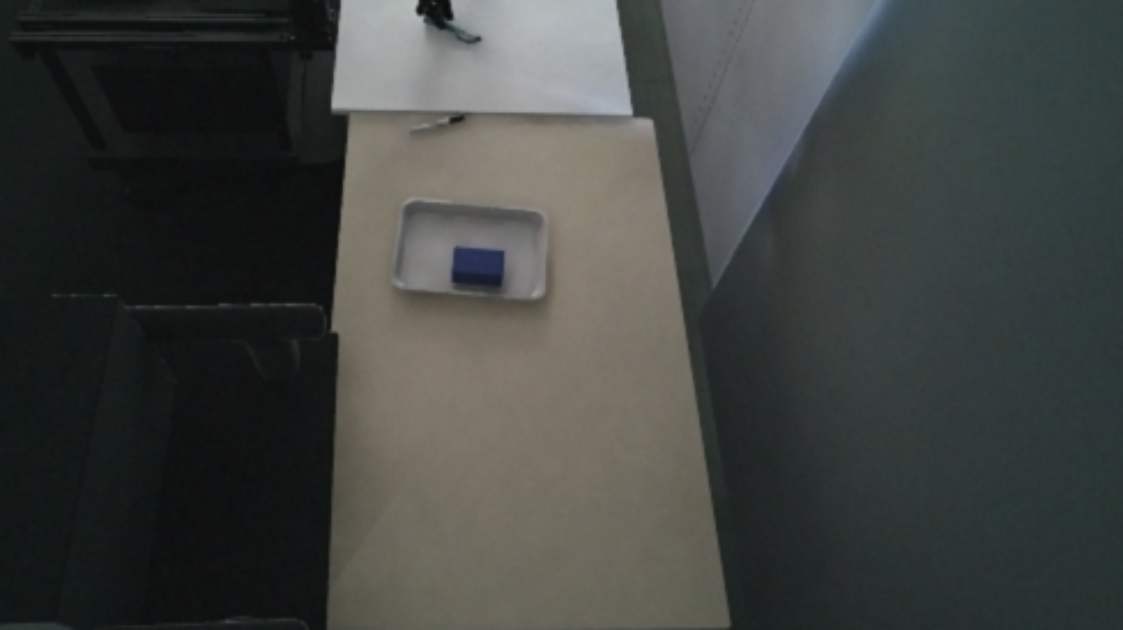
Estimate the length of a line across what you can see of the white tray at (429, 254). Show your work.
Actual size: about 32.9 cm
Edges: (396, 242), (545, 255)
Size in the image = sqrt((545 - 396)^2 + (255 - 242)^2) = 150 px
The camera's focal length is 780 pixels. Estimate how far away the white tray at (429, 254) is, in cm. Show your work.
Depth = focal length * actual size / size in the image = 780 * 32.9 / 150 = 171.1 cm
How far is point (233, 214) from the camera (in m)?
2.642
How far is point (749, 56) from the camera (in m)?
2.302
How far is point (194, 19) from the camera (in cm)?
201.3
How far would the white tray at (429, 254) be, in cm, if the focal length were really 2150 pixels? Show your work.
Depth = focal length * actual size / size in the image = 2150 * 32.9 / 150 = 471.6 cm
